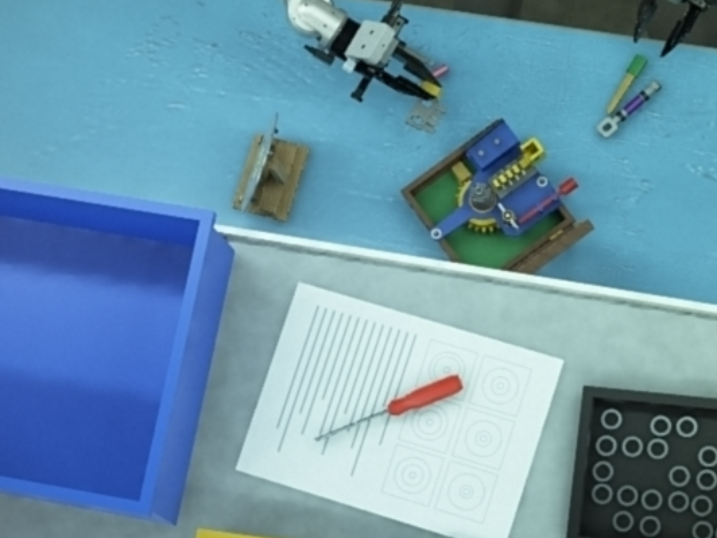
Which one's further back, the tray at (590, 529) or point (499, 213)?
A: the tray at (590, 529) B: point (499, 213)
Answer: B
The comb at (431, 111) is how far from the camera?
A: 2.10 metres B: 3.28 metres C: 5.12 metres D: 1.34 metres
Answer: B
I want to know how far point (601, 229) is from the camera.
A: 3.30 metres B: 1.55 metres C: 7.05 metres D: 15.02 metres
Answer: A
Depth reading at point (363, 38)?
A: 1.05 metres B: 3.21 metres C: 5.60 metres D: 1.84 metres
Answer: B
